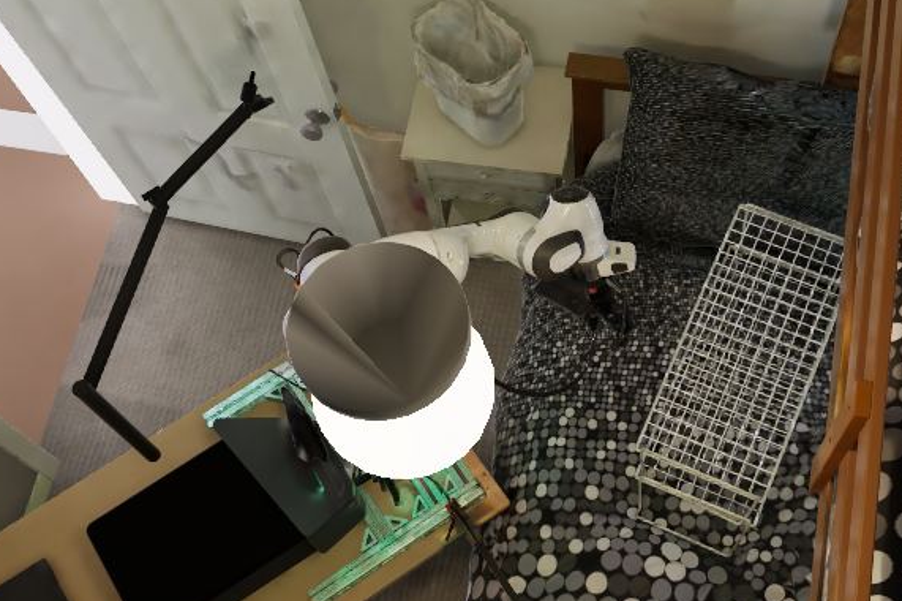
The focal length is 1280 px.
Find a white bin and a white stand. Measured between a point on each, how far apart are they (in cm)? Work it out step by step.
White bin: at (482, 49), depth: about 306.7 cm
White stand: at (751, 209), depth: about 255.4 cm
Offset in the image plane: about 67.7 cm
Depth offset = 306.7 - 255.4 = 51.3 cm
Distance = sqrt(offset in the image plane^2 + depth offset^2) = sqrt(67.7^2 + 51.3^2) = 84.9 cm
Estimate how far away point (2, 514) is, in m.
3.36
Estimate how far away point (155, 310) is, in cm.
378.4
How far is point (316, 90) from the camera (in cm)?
292.5
